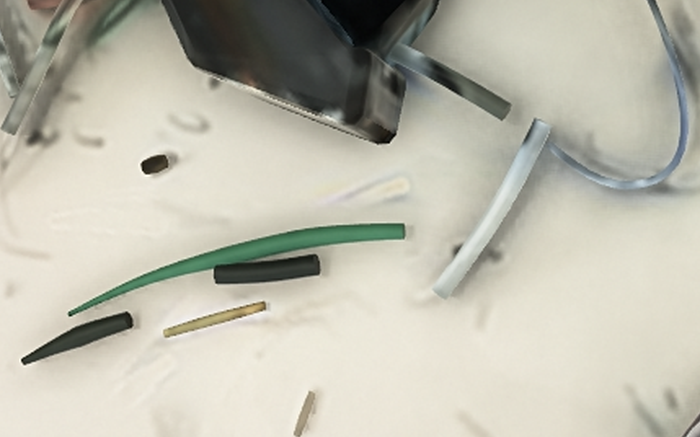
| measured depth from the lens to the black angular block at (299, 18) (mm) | 205 |
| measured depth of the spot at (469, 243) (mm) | 209 |
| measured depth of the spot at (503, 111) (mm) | 206 |
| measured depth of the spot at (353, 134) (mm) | 222 |
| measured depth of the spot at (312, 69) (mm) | 205 |
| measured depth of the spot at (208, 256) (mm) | 224 |
